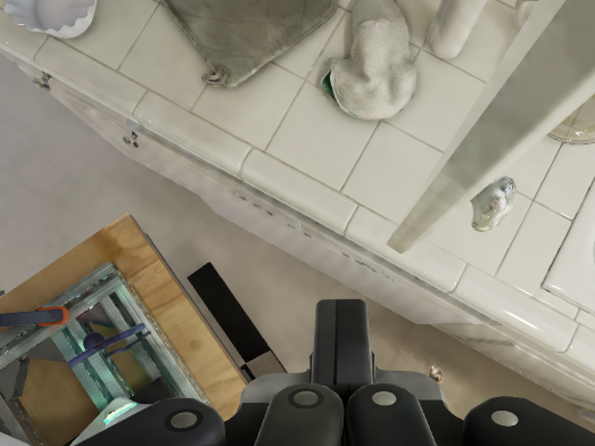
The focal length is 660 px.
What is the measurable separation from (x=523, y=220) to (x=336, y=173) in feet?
0.814

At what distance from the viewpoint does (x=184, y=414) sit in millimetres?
102

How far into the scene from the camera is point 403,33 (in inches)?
33.85

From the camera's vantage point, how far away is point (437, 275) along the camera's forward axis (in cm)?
82.3

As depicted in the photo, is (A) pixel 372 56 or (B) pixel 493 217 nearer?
(B) pixel 493 217

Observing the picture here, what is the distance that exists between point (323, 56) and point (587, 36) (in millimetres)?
812

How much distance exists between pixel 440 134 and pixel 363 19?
178 millimetres

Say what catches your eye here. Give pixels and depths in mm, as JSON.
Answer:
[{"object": "light grey rag", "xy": [380, 51], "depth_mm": 831}, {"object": "white fluted container", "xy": [38, 2], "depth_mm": 904}]

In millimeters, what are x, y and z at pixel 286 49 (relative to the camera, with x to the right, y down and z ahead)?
(-15, -229, 873)

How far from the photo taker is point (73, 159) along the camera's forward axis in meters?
1.826

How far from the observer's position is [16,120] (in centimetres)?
185.1

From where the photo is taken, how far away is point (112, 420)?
747mm

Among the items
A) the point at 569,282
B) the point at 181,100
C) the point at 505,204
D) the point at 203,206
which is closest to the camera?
the point at 505,204

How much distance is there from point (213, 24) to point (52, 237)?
1.108 metres

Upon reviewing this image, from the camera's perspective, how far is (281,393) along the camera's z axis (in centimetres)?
10.7

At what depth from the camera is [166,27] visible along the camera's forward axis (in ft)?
2.929

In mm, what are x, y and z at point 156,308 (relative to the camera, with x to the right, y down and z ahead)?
(-188, 115, 898)

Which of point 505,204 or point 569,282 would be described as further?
point 569,282
